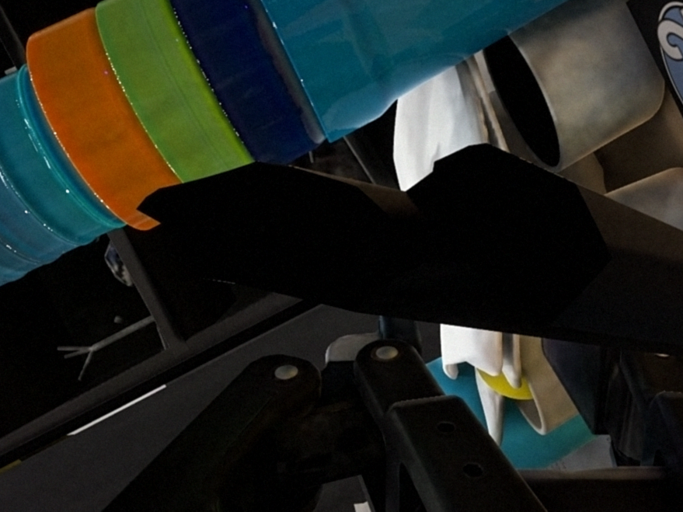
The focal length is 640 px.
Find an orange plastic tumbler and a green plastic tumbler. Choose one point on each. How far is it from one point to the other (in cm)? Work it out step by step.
Orange plastic tumbler: at (65, 85), depth ~ 22.0 cm
Green plastic tumbler: at (155, 45), depth ~ 22.0 cm
Offset across the image ~ 3.4 cm
Depth offset = 22.0 - 22.0 = 0.0 cm
Distance = sqrt(offset across the image**2 + depth offset**2) = sqrt(3.4**2 + 0.0**2) = 3.4 cm
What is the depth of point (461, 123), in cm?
28.3
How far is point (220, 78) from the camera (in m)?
0.22
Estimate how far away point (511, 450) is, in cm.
36.1
